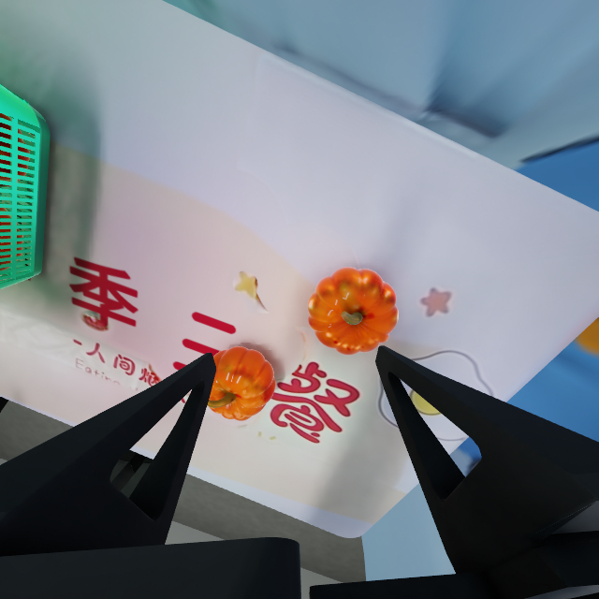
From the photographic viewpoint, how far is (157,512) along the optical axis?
6.8 centimetres

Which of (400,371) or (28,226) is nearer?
(400,371)

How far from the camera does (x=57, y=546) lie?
0.128 ft

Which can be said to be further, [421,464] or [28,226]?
[28,226]

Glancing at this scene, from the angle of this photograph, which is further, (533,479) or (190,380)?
(190,380)

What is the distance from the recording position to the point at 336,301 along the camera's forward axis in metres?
0.153

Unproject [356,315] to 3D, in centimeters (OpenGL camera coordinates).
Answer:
(4.6, -1.3, -14.9)

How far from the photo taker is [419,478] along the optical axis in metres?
0.080

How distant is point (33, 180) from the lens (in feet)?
0.626

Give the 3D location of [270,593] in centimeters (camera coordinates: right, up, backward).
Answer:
(-0.4, -4.1, -2.6)

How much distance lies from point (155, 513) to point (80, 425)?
46 millimetres

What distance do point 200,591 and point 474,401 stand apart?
0.077 m

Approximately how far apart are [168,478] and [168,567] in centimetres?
6.5

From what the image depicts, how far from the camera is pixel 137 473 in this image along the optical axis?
53.9cm

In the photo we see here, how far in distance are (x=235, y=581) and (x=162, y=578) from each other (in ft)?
0.036

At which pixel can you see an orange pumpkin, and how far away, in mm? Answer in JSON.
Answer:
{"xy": [361, 314], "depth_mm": 159}

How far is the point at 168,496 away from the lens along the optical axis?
0.233 feet

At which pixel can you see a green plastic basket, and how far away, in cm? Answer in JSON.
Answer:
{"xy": [18, 105], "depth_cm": 16.3}

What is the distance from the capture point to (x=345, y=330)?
162mm
